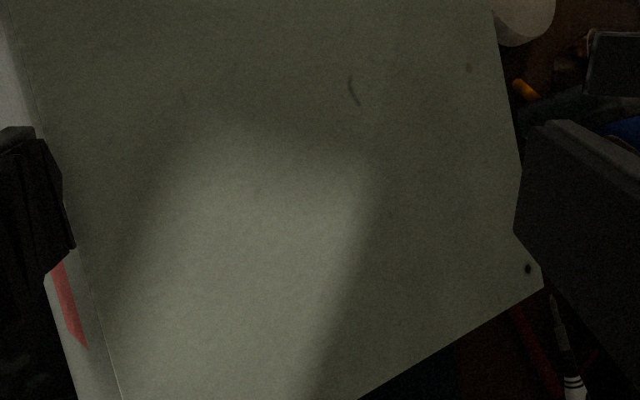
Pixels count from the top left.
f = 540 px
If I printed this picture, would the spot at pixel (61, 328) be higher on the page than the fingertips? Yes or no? No.
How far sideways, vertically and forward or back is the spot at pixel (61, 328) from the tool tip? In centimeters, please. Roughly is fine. It's 8 cm left, 8 cm down and 7 cm forward.
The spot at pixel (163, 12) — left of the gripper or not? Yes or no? yes
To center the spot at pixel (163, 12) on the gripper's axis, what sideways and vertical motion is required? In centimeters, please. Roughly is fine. In the gripper frame, pointing the fingers straight at the spot at pixel (163, 12) calls for a shift of 3 cm left and 2 cm up.
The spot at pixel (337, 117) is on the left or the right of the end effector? Looks like right.
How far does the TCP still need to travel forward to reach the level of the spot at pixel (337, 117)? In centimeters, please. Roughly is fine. 7 cm from the fingertips.
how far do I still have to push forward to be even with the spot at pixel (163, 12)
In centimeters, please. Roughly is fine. 6 cm from the fingertips.
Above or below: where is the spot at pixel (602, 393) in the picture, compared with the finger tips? In the picture, the spot at pixel (602, 393) is below the finger tips.
